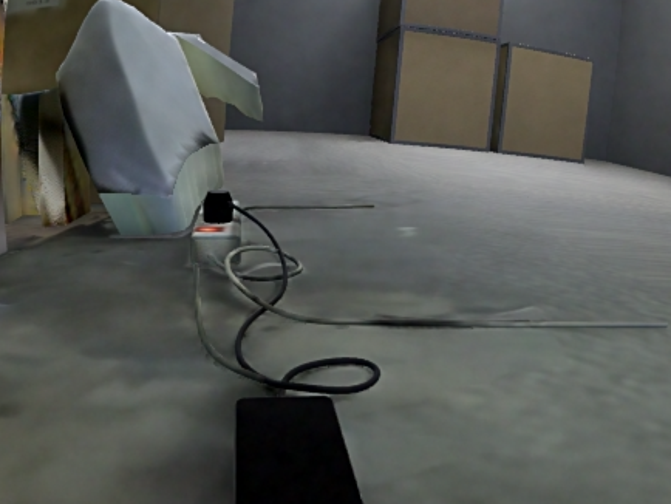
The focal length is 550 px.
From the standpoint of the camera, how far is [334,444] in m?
0.24

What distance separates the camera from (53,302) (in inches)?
18.68

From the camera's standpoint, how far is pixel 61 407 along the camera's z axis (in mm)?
304

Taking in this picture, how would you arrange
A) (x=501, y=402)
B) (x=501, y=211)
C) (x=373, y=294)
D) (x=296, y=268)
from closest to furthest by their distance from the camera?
(x=501, y=402) < (x=373, y=294) < (x=296, y=268) < (x=501, y=211)

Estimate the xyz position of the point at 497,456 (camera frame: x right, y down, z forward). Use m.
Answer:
(0.087, 0.111, 0.277)

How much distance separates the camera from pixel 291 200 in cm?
105.8

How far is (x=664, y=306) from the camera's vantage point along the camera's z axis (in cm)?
54.5

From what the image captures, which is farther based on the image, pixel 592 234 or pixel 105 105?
pixel 592 234

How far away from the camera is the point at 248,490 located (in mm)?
202

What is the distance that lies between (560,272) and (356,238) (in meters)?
0.28

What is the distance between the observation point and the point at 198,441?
0.930 feet

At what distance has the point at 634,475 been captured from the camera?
0.830 ft

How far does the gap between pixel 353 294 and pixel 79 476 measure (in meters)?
0.34

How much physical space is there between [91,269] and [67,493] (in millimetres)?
385

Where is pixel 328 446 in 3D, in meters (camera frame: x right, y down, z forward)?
(-0.004, 0.086, 0.235)

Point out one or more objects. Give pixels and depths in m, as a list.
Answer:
- black power adapter [314,480]: 0.211 m

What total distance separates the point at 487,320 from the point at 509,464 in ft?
0.73

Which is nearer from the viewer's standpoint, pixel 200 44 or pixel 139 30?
pixel 139 30
